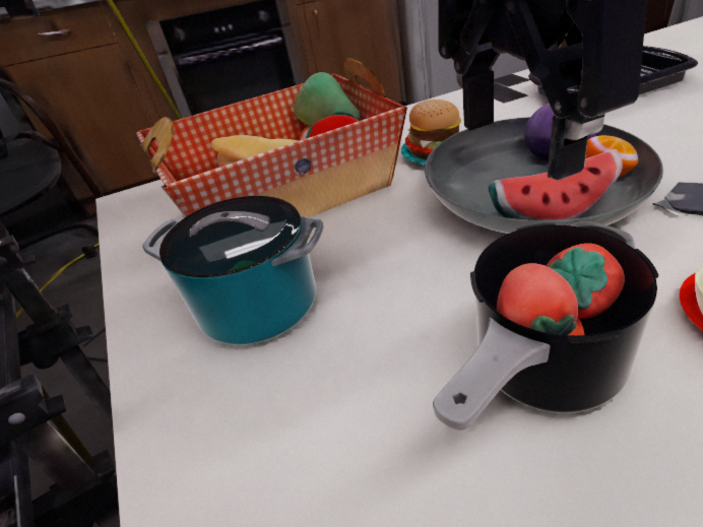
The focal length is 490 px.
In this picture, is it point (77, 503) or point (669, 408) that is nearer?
point (669, 408)

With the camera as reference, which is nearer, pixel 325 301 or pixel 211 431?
pixel 211 431

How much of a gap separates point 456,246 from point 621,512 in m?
0.28

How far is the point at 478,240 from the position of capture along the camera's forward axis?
19.18 inches

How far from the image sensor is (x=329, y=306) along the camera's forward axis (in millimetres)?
447

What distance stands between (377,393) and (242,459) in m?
0.10

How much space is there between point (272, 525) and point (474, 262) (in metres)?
0.28

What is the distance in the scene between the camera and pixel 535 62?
0.789 feet

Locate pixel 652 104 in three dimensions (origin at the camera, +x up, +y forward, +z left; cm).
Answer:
(23.4, 67.9, -44.2)

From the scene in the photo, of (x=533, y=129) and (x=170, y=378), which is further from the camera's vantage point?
(x=533, y=129)

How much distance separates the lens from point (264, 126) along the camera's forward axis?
0.65 metres

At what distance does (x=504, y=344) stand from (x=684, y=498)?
133 millimetres

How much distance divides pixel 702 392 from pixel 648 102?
540 mm

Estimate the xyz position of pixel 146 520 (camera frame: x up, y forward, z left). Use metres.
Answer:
(-0.158, 0.317, 0.124)

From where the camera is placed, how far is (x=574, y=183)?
451 millimetres

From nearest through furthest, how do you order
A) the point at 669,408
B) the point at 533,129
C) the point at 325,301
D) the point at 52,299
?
the point at 669,408 → the point at 325,301 → the point at 533,129 → the point at 52,299

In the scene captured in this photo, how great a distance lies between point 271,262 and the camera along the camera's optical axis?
0.38 metres

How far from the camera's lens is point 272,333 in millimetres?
414

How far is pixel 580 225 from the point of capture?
13.98 inches

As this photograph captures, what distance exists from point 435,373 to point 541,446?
0.301 ft

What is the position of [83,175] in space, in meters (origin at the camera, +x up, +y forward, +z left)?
(0.305, 1.810, 0.914)

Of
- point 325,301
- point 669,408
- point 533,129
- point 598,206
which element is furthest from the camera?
point 533,129

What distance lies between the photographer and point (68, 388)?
60.24 inches
